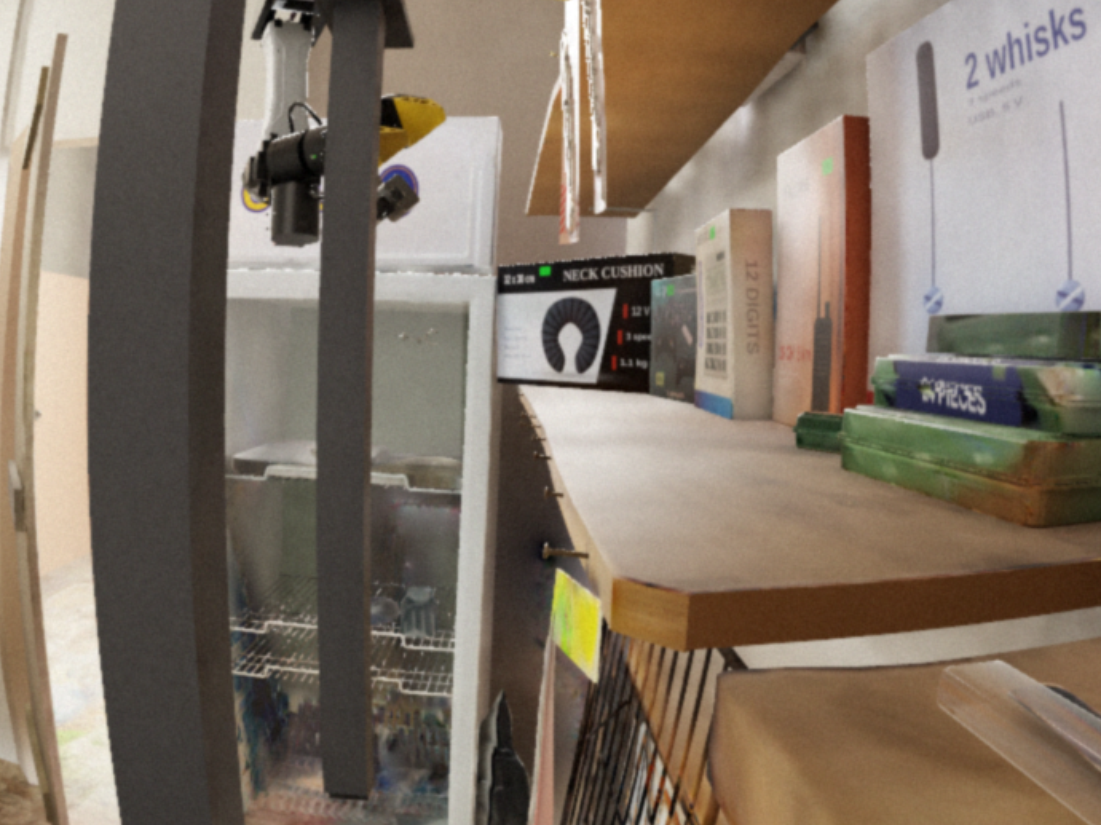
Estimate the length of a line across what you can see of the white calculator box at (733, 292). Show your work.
True span ≈ 19.4 cm
Edges: (733, 209), (733, 419)
Apparent span = 419 - 209 = 210 px
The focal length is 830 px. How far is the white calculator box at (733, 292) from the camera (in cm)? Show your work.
Depth = focal length · true span / apparent span = 830 · 19.4 / 210 = 76.7 cm
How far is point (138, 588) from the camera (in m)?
0.286
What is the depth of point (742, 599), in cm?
22.3
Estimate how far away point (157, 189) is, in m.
0.284
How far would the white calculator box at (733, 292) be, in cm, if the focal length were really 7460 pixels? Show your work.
Depth = focal length · true span / apparent span = 7460 · 19.4 / 210 = 689.2 cm
